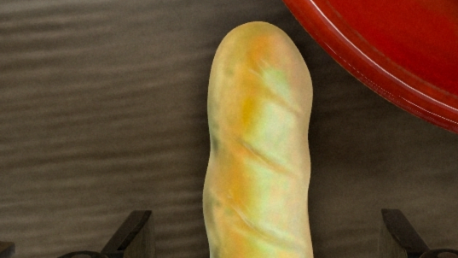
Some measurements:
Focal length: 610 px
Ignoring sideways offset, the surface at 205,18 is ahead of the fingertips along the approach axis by 0.012 metres.
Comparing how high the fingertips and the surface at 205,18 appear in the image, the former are lower.
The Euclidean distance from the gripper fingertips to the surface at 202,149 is 0.033 metres.
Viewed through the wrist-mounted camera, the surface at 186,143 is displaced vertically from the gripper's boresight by 0.025 metres up.
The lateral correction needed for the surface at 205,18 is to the left.
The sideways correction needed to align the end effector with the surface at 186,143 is 0.025 metres to the left.
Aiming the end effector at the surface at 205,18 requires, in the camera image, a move up.
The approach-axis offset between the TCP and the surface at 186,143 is 0.012 metres.
